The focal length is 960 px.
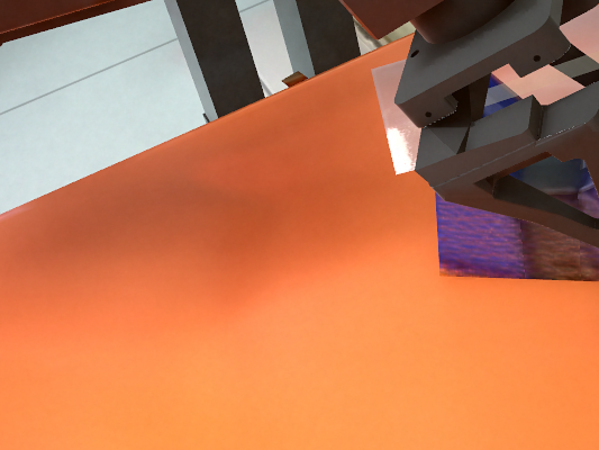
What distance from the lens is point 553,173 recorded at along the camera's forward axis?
0.40 metres

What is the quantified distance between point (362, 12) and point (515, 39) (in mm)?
55

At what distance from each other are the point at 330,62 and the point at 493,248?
0.46 meters

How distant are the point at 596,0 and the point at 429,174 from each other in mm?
88

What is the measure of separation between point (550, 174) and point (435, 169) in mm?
80

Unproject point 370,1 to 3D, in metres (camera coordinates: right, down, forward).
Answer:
(0.024, -0.077, 0.332)

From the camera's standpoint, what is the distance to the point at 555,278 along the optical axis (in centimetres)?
41.9

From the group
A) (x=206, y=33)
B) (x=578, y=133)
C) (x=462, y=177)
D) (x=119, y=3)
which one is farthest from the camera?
(x=206, y=33)

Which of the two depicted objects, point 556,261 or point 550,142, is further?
point 556,261

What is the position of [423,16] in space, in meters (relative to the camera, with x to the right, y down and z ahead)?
(0.044, -0.075, 0.345)

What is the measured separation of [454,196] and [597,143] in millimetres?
54

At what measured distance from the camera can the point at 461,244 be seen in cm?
42.0

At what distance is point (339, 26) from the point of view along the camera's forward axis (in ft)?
2.70

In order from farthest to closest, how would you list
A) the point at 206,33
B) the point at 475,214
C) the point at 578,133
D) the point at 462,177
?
the point at 206,33 → the point at 475,214 → the point at 462,177 → the point at 578,133

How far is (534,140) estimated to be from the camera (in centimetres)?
31.9

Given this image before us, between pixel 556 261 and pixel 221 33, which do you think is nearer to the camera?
pixel 556 261

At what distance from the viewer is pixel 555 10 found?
0.31 meters

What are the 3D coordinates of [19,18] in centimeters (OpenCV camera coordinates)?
(-11.2, -8.3, 38.1)

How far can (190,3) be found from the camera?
75.7 cm

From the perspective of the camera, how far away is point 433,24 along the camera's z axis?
346 millimetres

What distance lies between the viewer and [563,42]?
0.31m

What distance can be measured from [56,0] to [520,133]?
18.6cm

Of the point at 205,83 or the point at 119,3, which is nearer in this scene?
the point at 119,3
